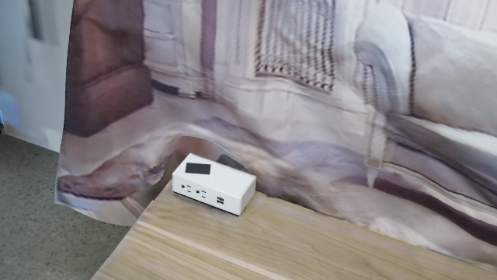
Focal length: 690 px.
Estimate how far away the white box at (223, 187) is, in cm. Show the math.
Real span ~ 14.9 cm
Opposite edges: (175, 169), (251, 198)
Span in the image = sqrt((251 - 175)**2 + (198 - 169)**2) = 81 px
Depth = focal length * real span / span in the image = 690 * 14.9 / 81 = 126.9 cm
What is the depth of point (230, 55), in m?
1.133
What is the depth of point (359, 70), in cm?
106.5
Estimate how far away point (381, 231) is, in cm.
128.0
